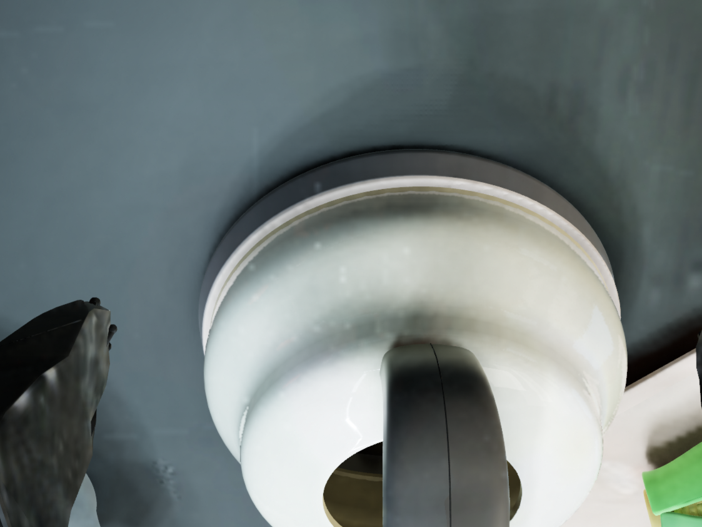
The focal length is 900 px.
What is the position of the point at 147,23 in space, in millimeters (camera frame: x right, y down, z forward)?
(-50, -59, 222)

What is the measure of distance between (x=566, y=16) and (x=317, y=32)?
62 millimetres

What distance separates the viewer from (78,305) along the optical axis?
91 mm

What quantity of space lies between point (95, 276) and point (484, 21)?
0.14 meters

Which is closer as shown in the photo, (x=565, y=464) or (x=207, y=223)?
(x=565, y=464)

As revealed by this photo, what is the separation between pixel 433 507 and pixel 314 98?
4.37 inches

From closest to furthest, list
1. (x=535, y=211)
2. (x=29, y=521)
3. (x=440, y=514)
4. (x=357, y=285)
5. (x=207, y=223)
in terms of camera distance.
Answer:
(x=29, y=521)
(x=440, y=514)
(x=357, y=285)
(x=535, y=211)
(x=207, y=223)

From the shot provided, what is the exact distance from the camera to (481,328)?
21.4 cm

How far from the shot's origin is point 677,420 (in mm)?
311

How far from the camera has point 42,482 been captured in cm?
8.1

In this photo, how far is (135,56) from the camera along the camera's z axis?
0.23 meters

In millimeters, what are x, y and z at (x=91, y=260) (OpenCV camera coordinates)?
(-77, -1, 269)

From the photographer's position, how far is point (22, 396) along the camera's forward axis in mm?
77

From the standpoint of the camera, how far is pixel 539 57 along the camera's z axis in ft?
0.75

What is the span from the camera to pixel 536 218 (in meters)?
0.24

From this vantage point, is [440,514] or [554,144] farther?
[554,144]

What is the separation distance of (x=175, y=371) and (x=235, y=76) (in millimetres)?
111

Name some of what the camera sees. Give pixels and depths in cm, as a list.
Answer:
- kettle [472,354]: 20.5 cm
